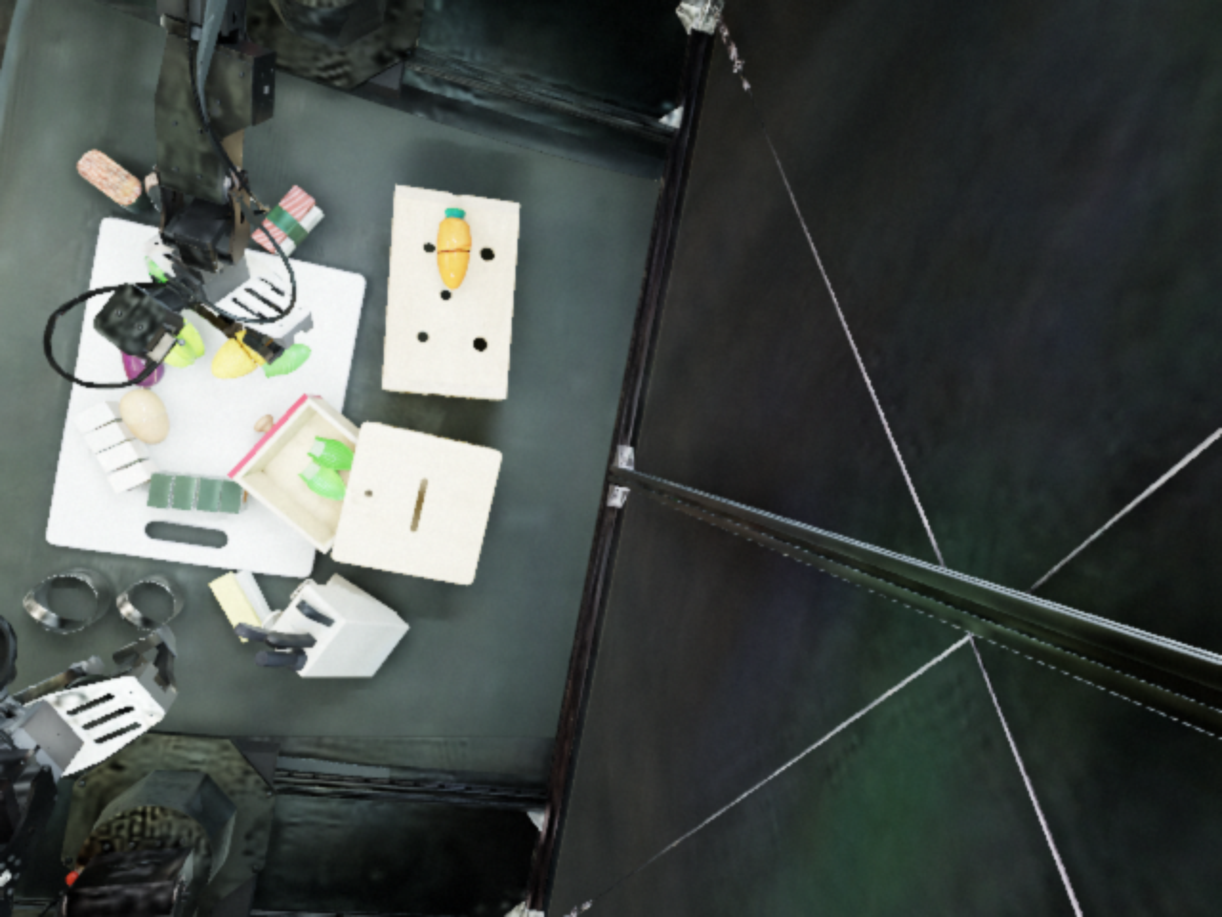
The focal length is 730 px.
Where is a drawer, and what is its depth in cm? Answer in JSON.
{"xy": [270, 469], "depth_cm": 83.8}
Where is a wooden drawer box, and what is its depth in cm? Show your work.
Location: (386, 512)
Opposite edges: (347, 489), (486, 521)
Apparent size = √((486 - 347)² + (521 - 489)²) = 143 px
Physical size ≈ 15.0 cm
Distance = focal length × physical size / apparent size = 730 × 15.0 / 143 = 76.6 cm
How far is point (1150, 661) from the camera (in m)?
0.224
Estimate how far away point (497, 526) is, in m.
0.915
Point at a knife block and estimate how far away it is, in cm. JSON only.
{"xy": [333, 654], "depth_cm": 76.4}
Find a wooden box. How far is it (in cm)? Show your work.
Location: (417, 224)
Opposite edges: (443, 395), (457, 196)
Apparent size = √((457 - 443)² + (395 - 196)²) = 199 px
Physical size ≈ 20.6 cm
Distance = focal length × physical size / apparent size = 730 × 20.6 / 199 = 75.6 cm
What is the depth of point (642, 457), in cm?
88.1
